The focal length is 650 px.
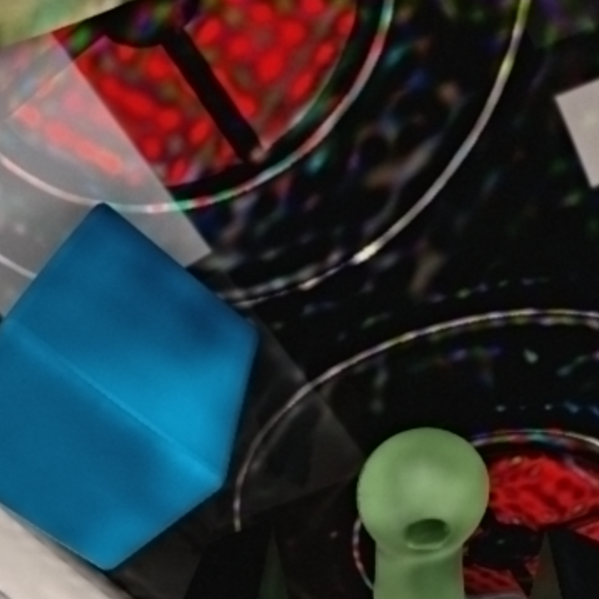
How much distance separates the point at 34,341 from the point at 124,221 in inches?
1.10

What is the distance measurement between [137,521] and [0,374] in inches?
0.98

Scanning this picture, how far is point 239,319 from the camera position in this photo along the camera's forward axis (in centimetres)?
9.2

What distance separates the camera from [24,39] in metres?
0.077

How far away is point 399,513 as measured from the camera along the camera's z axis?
0.289ft

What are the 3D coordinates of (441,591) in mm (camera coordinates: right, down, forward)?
(24, 50, 102)

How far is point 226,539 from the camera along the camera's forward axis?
9.2cm

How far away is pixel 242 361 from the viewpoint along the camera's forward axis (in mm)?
87

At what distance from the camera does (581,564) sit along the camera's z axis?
80mm

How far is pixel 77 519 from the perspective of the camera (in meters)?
0.077

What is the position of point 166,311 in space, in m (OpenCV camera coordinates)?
(-0.017, 0.001, 0.081)

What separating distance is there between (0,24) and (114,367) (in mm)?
48

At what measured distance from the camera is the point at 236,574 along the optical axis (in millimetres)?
85
